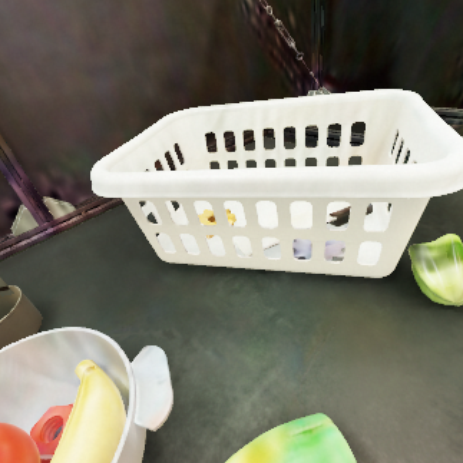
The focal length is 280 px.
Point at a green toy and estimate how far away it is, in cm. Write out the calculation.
Position in the image: (452, 278)
Edge pixels: (440, 238), (461, 305)
Apparent span = sqrt((461 - 440)^2 + (305 - 238)^2) = 70 px
True span ≈ 4.8 cm
Distance from the camera = focal length * true span / apparent span = 280 * 4.8 / 70 = 19.2 cm
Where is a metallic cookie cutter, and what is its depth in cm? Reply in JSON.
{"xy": [12, 323], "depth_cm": 22.6}
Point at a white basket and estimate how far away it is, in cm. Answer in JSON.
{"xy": [446, 162], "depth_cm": 15.2}
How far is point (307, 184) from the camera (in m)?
0.169
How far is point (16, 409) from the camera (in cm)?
18.0
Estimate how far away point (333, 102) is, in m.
0.306
